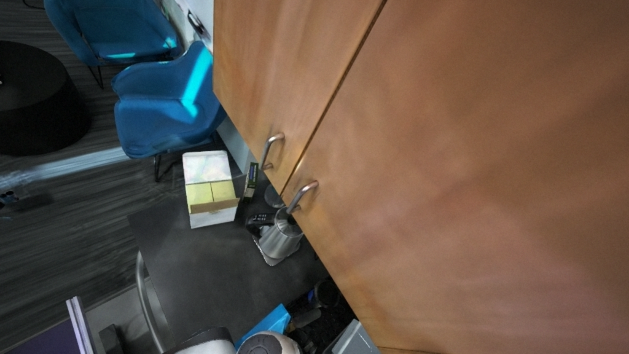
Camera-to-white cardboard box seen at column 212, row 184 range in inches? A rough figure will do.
~33 inches
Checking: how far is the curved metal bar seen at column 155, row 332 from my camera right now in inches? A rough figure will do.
~30 inches
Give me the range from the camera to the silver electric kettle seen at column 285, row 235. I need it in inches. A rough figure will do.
~30 inches
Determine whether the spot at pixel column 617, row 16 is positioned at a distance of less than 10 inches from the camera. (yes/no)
Yes
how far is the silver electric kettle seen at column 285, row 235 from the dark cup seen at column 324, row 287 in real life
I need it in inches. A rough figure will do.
~9 inches
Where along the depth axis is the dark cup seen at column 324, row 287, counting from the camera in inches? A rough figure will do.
~30 inches
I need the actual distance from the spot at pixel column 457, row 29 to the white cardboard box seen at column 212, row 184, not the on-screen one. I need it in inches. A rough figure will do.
~33 inches
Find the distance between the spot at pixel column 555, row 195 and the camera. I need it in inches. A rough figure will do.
~7 inches
